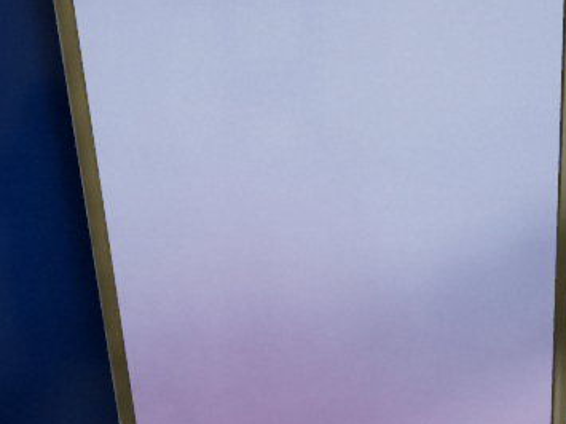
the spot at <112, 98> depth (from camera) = 127 millimeters
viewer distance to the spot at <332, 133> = 128 millimeters
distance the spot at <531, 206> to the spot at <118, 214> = 63 millimeters
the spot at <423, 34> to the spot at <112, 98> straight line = 46 millimeters
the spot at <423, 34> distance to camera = 123 millimeters
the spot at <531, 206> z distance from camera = 130 millimeters
